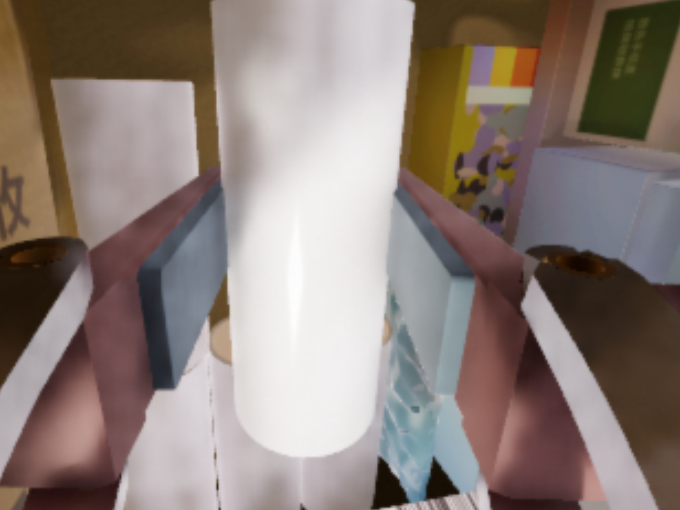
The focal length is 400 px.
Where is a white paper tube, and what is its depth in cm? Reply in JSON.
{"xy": [301, 115], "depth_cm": 7.0}
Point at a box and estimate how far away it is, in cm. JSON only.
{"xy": [548, 120], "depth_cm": 14.7}
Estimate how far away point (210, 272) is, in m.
0.08
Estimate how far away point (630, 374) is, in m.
0.03
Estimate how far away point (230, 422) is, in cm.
16.2
